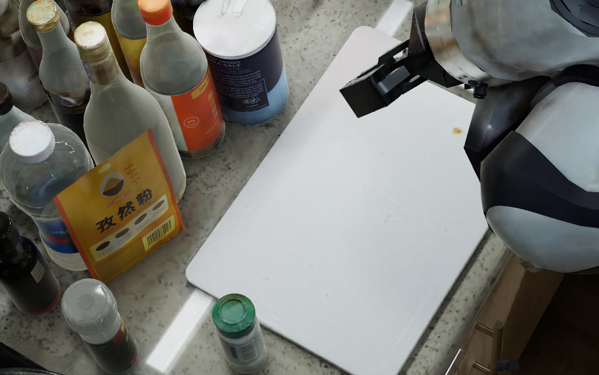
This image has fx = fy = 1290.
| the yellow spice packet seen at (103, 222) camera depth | 4 ft |
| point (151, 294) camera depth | 4 ft |
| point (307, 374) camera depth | 4 ft |
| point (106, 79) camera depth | 4 ft |
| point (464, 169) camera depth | 5 ft |
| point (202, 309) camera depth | 4 ft |
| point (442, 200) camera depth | 4 ft |
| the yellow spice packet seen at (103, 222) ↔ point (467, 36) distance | 2 ft |
